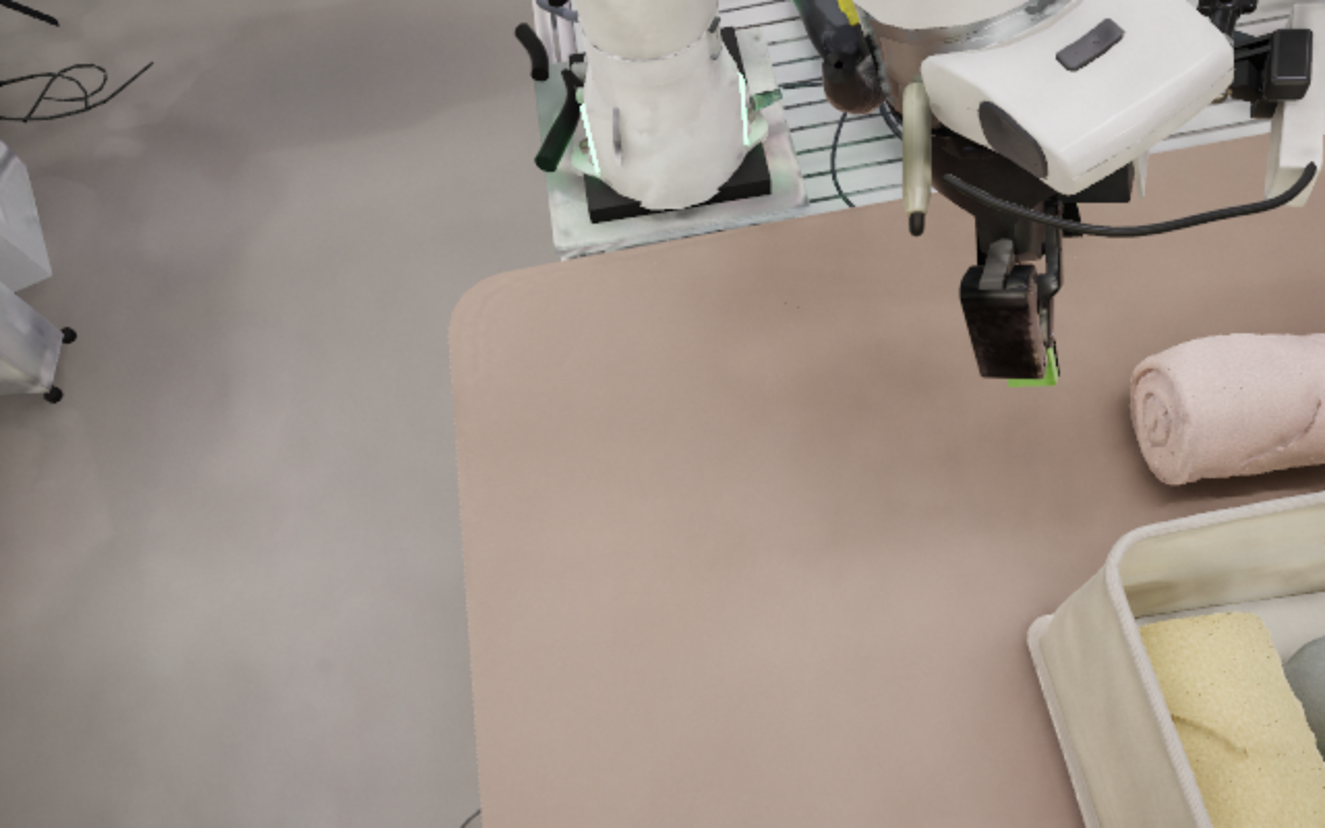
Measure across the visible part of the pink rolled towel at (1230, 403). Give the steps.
Real size: about 8.2 cm
Endpoints: (1222, 335), (1240, 473)
Size in the image = sqrt((1240 - 1222)^2 + (473 - 335)^2) = 139 px
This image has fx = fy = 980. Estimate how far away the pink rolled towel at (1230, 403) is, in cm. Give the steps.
Distance from the camera = focal length * real size / size in the image = 980 * 8.2 / 139 = 57.8 cm
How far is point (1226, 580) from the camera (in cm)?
54.5
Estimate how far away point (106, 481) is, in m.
1.729
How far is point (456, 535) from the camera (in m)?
1.615
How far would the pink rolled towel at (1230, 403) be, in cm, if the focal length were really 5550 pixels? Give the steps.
Distance from the camera = focal length * real size / size in the image = 5550 * 8.2 / 139 = 327.4 cm
